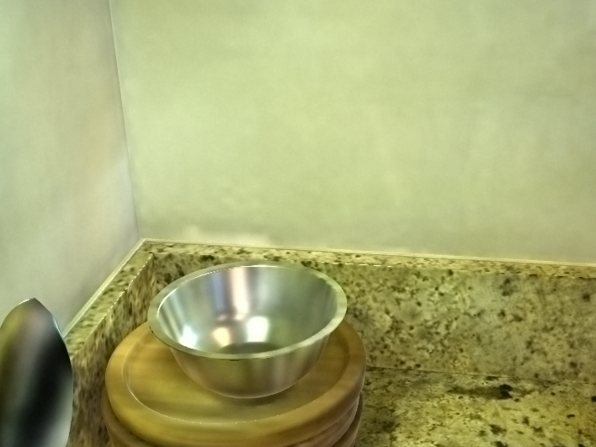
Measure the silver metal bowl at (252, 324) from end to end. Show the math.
True size ≈ 12.4 cm
Edges: (150, 329), (333, 329)
Apparent size = 333 - 150 = 183 px
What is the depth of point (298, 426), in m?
0.65
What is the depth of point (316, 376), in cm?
70.0
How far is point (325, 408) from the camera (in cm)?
65.8
